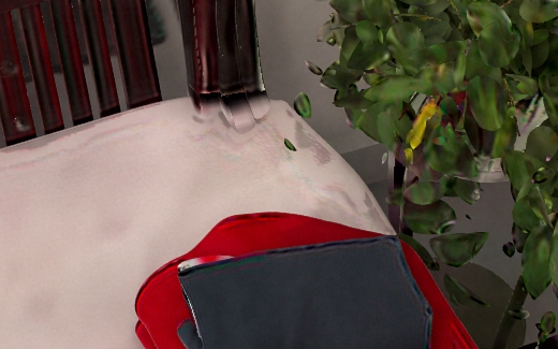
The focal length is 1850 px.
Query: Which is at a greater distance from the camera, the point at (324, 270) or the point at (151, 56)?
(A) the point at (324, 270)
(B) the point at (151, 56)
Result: (B)
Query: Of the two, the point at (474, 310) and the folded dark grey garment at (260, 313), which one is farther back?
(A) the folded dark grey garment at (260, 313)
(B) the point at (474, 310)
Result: (B)
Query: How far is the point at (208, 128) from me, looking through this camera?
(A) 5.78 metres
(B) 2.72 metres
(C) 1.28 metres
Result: (B)
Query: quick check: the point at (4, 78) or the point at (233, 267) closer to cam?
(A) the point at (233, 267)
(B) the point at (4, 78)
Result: (A)
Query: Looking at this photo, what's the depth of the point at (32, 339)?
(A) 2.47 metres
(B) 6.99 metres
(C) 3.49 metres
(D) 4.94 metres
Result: (A)
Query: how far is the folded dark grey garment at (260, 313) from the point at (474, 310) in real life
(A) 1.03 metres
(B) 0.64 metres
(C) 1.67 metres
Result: (B)
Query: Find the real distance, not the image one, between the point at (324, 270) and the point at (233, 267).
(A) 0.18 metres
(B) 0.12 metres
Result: (B)
